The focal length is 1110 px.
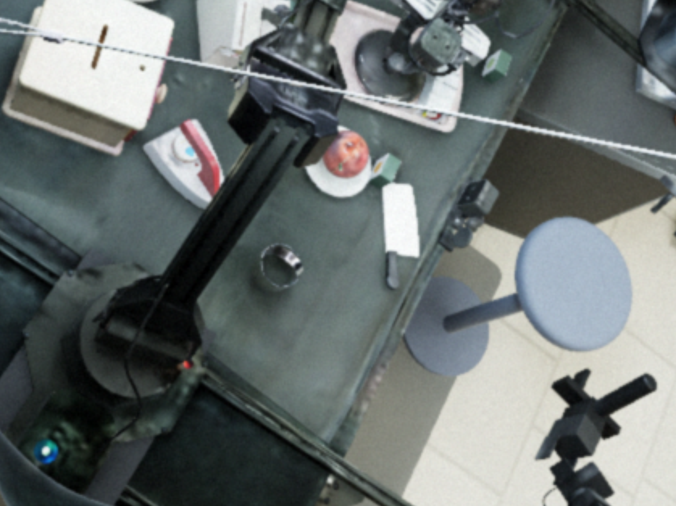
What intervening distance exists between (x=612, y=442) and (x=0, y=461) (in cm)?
185.7

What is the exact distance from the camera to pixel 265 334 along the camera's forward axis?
1389 mm

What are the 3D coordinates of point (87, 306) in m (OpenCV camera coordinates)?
(-0.275, 0.060, 1.213)

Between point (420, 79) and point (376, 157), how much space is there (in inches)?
5.49

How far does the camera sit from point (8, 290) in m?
1.259

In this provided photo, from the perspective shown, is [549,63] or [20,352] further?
[549,63]

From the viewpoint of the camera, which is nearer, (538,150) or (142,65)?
(142,65)

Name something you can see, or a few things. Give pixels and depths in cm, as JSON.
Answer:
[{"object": "white wedge-shaped appliance", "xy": [194, 158], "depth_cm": 136.3}, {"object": "small green block", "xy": [379, 179], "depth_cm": 149.0}, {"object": "round metal utensil", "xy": [283, 252], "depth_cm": 135.7}]

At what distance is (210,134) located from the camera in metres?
1.420

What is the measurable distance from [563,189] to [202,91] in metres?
1.063

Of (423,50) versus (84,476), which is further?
(423,50)

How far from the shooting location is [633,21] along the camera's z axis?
2180mm

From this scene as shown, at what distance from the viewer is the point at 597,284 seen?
2.028 meters

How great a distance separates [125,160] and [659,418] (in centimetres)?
170.6

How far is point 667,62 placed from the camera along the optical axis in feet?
5.857

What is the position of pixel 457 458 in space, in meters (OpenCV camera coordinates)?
(0.253, 0.436, 2.357)

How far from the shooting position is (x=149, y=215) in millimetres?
1356

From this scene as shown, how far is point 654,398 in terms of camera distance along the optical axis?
2637 millimetres
